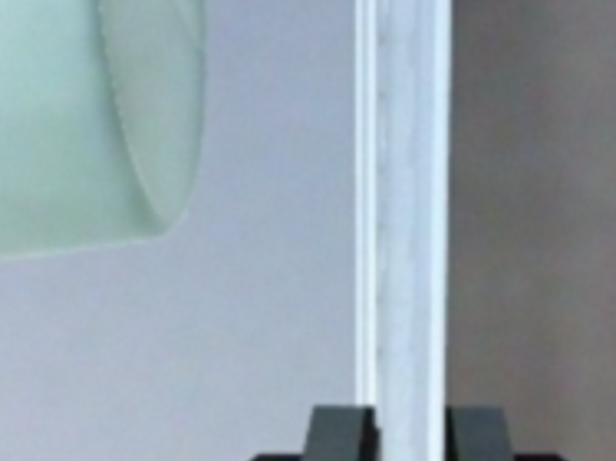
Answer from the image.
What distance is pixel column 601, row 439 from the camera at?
Roughly 8.1 inches.
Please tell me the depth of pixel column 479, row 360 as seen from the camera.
Its depth is about 8.2 inches.
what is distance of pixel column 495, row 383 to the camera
Looks like 8.2 inches.
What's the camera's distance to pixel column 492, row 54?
Looks like 7.9 inches.
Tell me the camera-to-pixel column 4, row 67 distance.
It's 5.6 inches away.
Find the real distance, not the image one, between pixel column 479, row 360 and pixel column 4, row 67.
I get 3.5 inches.
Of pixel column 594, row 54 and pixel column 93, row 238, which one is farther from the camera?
Pixel column 594, row 54 is further.
